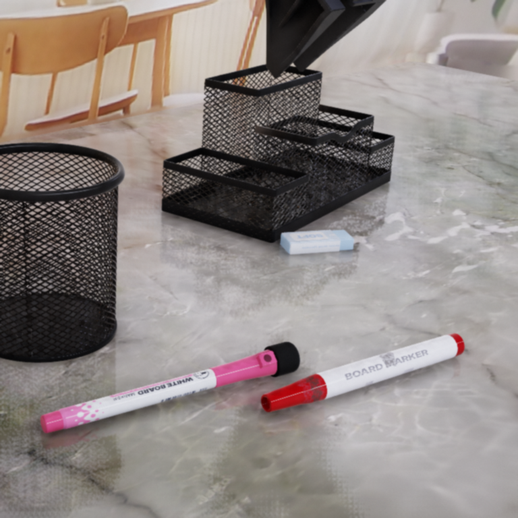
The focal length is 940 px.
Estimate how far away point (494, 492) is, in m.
0.424
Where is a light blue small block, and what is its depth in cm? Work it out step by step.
Position in the image: (324, 237)
Edge pixels: (279, 243), (353, 239)
Size in pixels = √((353 − 279)² + (243 − 239)²) = 74 px
Physical size ≈ 5.4 cm
Depth = focal length × physical size ÷ size in pixels = 940 × 5.4 ÷ 74 = 68.6 cm
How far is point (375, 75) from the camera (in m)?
1.298
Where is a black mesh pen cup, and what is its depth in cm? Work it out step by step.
Position in the image: (72, 336)
Edge pixels: (62, 143), (62, 360)
Size in pixels = 360 − 143 = 217 px
Physical size ≈ 12.7 cm
Depth = focal length × physical size ÷ size in pixels = 940 × 12.7 ÷ 217 = 55.0 cm
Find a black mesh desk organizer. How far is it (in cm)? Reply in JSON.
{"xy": [303, 197], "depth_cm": 71.2}
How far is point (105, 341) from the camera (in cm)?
52.7
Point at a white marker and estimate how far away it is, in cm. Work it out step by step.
Position in the image: (334, 383)
Edge pixels: (388, 352), (396, 376)
Size in pixels = √((396 − 388)² + (376 − 352)²) = 25 px
Physical size ≈ 1.4 cm
Depth = focal length × physical size ÷ size in pixels = 940 × 1.4 ÷ 25 = 52.6 cm
